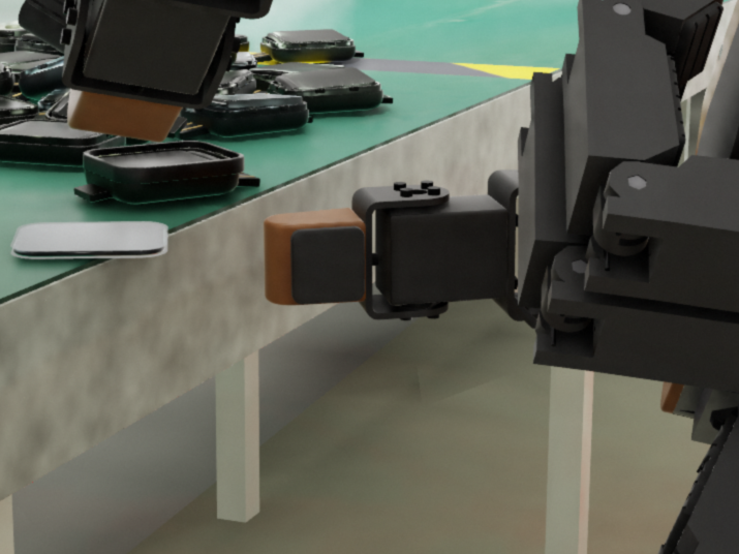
Between the grey cover @ <117, 240> and pixel <644, 116>, which is further from where the shot was taken? The grey cover @ <117, 240>
Pixel <432, 166> and pixel <493, 267>: which of them is farther from the lens? Pixel <432, 166>
Need to know if pixel <447, 506> is further from the camera than pixel <657, 245>. Yes
Can you tell me which is farther away, pixel <470, 535> or pixel <448, 237>? Pixel <470, 535>
